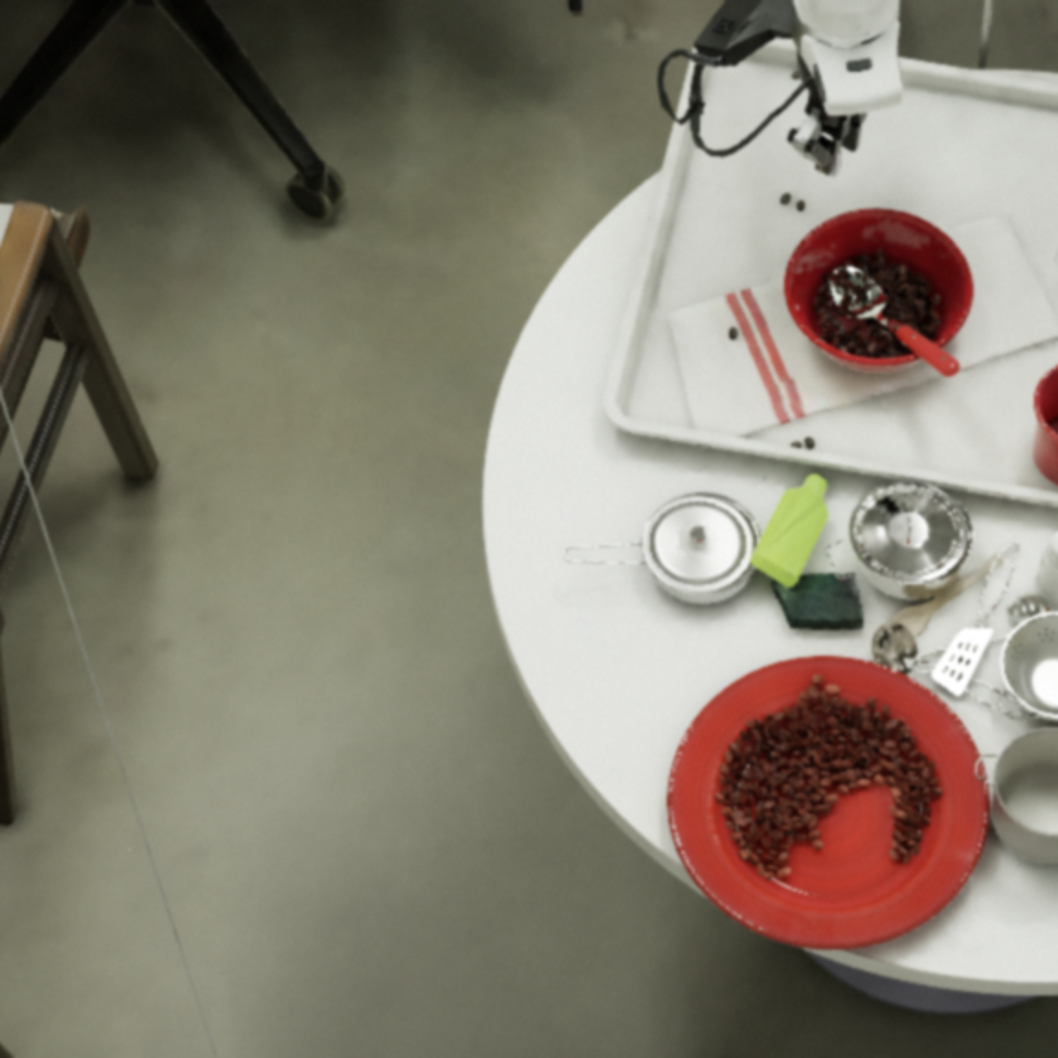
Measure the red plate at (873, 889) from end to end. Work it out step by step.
Real size ~ 26.0 cm
Edges: (667, 802), (990, 802)
Apparent size = 990 - 667 = 323 px
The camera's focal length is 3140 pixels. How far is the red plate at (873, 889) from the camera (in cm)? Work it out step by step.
Distance from the camera = focal length * real size / apparent size = 3140 * 26.0 / 323 = 252.8 cm
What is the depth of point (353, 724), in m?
3.396
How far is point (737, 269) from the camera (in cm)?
280.8
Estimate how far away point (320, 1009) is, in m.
3.232
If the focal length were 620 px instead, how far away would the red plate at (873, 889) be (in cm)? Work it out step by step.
Distance from the camera = focal length * real size / apparent size = 620 * 26.0 / 323 = 49.9 cm
